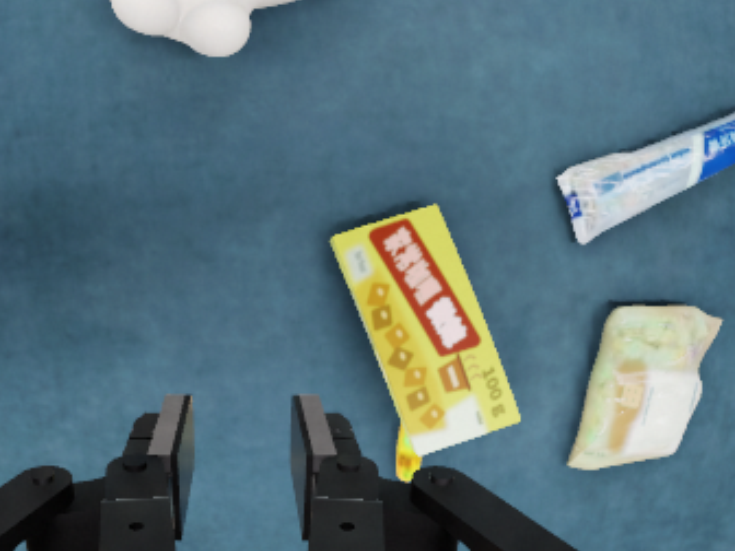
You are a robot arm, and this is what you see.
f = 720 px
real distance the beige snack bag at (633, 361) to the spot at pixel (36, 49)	46.0 cm.
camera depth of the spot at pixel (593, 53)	48.8 cm.
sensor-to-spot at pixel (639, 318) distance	50.6 cm.
